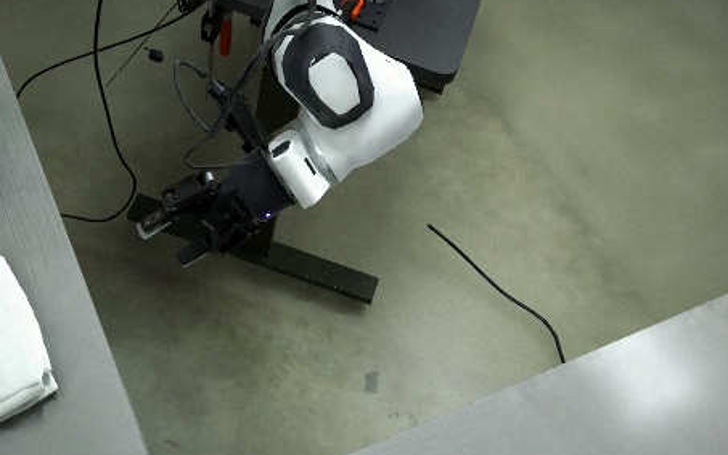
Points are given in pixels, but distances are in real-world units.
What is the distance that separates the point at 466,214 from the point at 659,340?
1.32 meters

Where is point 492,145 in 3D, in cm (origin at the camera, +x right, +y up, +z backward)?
(38.6, 24.5, -236.9)

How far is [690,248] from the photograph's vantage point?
2285 millimetres

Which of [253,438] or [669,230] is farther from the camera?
[669,230]

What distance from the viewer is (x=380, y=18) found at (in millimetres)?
1272

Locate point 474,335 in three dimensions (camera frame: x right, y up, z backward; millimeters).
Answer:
(274, -266, -1938)

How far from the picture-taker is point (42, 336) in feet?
2.34

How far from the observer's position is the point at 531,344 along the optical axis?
1.96 metres

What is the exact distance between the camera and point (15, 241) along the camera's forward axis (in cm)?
76.6

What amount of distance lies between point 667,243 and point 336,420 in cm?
115.4

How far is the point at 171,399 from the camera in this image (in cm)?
167.3

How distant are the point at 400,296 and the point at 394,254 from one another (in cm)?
12.7

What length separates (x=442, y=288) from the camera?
200.4 centimetres

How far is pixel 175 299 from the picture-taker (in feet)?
5.97

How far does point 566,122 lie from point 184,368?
1.45 metres

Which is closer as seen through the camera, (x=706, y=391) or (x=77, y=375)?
(x=77, y=375)

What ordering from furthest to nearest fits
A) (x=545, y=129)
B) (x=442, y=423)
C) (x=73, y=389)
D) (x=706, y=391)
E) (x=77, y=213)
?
(x=545, y=129)
(x=77, y=213)
(x=706, y=391)
(x=442, y=423)
(x=73, y=389)

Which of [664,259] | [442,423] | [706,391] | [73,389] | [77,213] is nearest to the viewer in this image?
[73,389]

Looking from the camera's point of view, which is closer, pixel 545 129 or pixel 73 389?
pixel 73 389

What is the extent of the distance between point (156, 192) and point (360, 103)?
4.175 feet

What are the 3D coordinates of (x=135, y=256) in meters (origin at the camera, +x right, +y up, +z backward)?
(-0.539, -0.069, -1.869)

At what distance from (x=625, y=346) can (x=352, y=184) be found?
1368 millimetres

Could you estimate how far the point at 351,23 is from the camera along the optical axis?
126.2 centimetres
